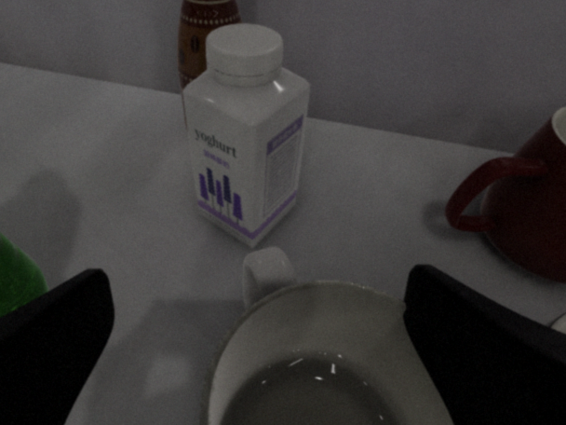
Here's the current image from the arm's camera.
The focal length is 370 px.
* **nearer of the white yogurt bottle at 248,81 and the point at 513,20:** the white yogurt bottle at 248,81
* **proximity winner the point at 472,327 vs the point at 343,343:** the point at 472,327
* **depth at the point at 331,67:** 331 mm
* **the point at 100,22 depth (from camera):** 350 mm
* **the point at 223,319 depth value:** 211 mm
* **distance the point at 100,22 to the white yogurt bottle at 248,81:** 262 mm
* **estimated 3D distance, the point at 513,20 to the point at 343,343:** 265 mm
* **the point at 350,311 observed depth:** 143 mm
